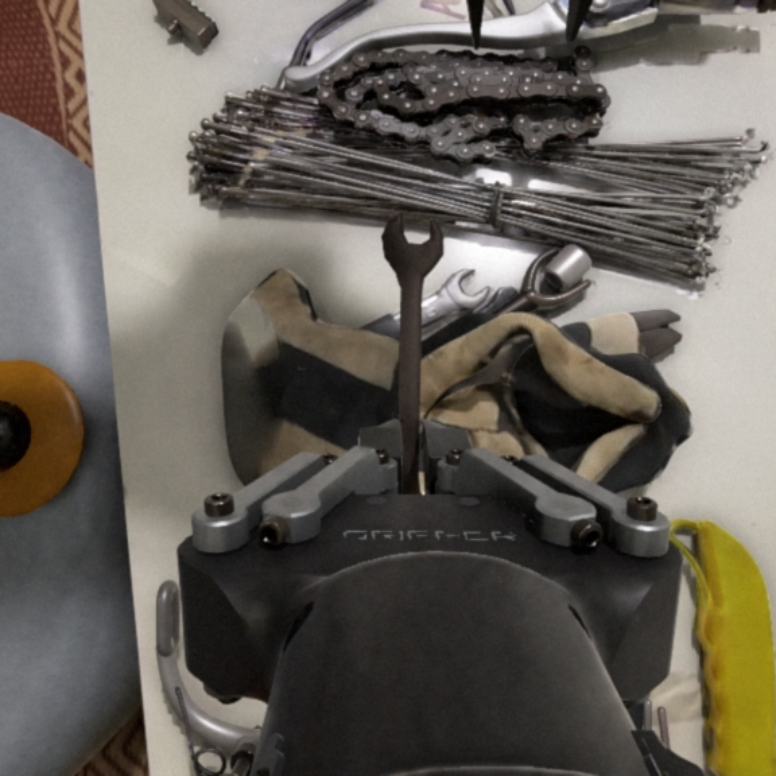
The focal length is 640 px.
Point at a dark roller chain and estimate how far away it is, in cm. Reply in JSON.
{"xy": [528, 85], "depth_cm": 34.0}
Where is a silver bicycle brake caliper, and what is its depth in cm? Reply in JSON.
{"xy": [201, 724], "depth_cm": 30.1}
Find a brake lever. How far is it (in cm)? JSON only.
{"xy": [414, 37], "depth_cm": 35.9}
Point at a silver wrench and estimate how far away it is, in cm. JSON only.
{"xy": [450, 305], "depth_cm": 34.5}
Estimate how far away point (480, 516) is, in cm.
13.1
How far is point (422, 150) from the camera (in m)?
0.361
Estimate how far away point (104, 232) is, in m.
0.364
